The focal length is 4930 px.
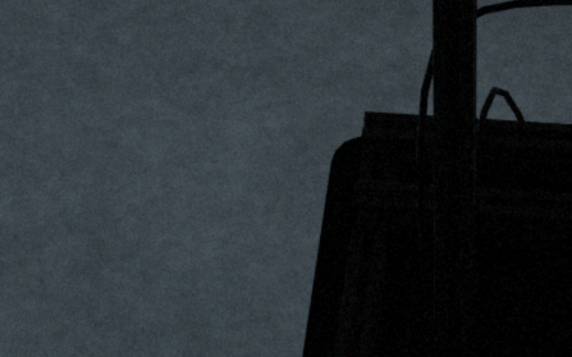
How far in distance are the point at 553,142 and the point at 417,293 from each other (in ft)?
0.38

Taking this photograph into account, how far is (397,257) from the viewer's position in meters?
2.77

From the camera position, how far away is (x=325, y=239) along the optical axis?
278.3cm

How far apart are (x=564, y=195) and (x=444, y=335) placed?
0.21 metres

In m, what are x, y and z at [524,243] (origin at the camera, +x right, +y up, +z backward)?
(0.134, -0.037, -2.777)

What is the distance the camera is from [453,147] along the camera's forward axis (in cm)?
247.1

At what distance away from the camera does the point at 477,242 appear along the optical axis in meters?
2.78

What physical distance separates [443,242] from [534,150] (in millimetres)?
274

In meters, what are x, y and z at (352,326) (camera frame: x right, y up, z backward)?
(0.037, -0.082, -2.718)

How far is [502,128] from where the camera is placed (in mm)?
2785

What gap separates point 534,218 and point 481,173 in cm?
8.6

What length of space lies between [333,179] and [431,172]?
5.6cm

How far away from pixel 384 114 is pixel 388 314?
123mm

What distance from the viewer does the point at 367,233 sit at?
2767 mm

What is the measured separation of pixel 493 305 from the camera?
9.008ft

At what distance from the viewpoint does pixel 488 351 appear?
2.72 meters

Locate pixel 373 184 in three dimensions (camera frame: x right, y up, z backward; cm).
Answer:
(4.9, -0.4, -275.6)

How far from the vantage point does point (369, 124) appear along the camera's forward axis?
2.80 m
